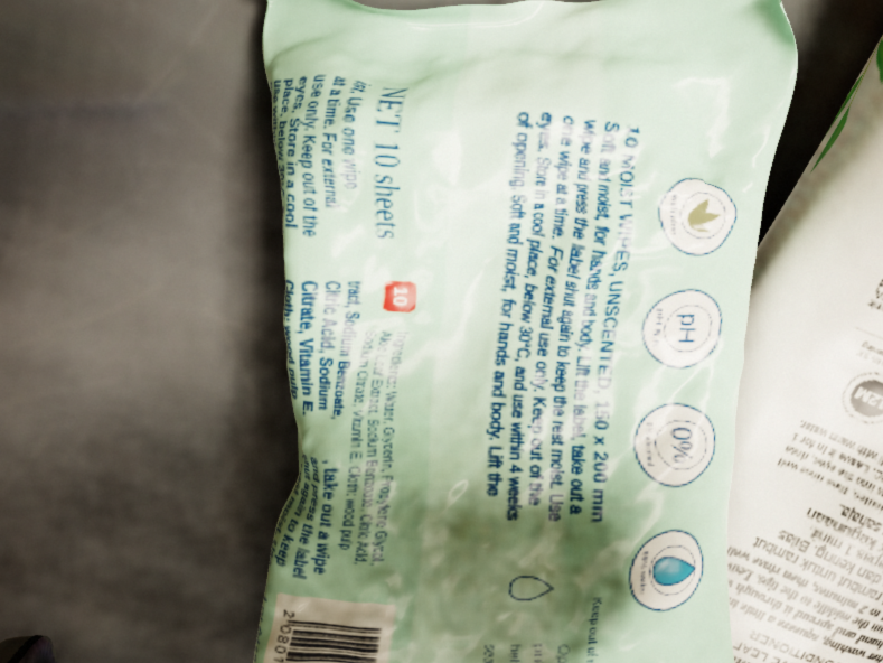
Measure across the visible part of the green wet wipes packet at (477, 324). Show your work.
Actual size ≈ 6.9 cm
Opposite edges: (283, 323), (746, 327)
Size in pixels = sqrt((746 - 283)^2 + (327 - 323)^2) = 463 px
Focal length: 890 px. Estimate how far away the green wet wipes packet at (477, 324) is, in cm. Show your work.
Distance from the camera = focal length * actual size / size in pixels = 890 * 6.9 / 463 = 13.3 cm
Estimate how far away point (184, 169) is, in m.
0.143
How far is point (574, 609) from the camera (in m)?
0.128
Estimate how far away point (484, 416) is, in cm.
13.2
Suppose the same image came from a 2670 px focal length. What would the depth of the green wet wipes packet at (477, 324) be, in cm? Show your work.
Distance from the camera = focal length * actual size / size in pixels = 2670 * 6.9 / 463 = 39.8 cm
